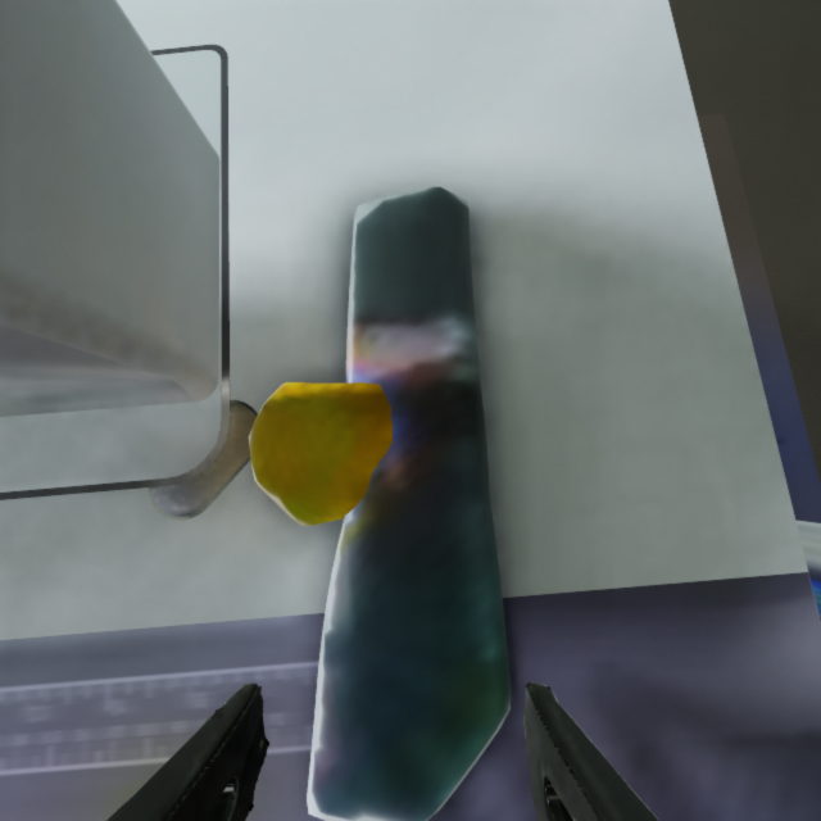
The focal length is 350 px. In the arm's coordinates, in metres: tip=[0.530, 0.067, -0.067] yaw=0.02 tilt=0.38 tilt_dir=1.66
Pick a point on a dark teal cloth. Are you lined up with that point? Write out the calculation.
Dark teal cloth: at (377, 749)
Spot straight below the gripper: (399, 654)
Gap right in the picture ≈ -0.006 m
Gap up in the picture ≈ -0.025 m
Picture right, in the arm's axes = (cos(yaw), sin(yaw)) = (cos(0.02), sin(0.02)) = (1.000, 0.020)
Picture up, in the arm's axes = (-sin(yaw), cos(yaw)) = (-0.020, 1.000)
Move = gap right × picture right + gap up × picture up = -0.006 × (1.000, 0.020) + (-0.025) × (-0.020, 1.000) = (-0.005, -0.025) m
Goal = tip + move = (0.530, 0.067) + (-0.005, -0.025) = (0.525, 0.042) m
Length of the move = √((-0.005)² + (-0.025)²) = 0.025 m
Lined up (within 0.02 m)? 0.025 ≥ 0.02, so no
